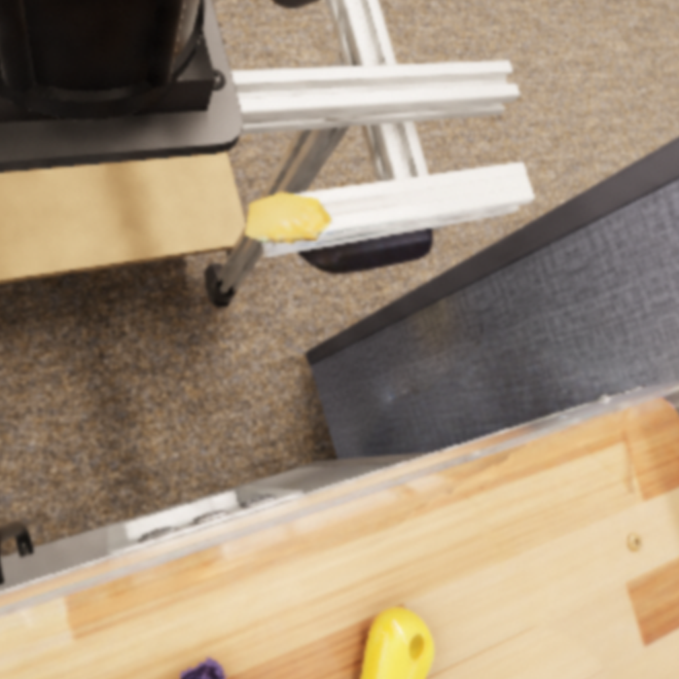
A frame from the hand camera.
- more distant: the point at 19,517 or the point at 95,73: The point at 19,517
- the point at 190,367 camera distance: 0.76 meters
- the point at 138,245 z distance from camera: 0.60 meters
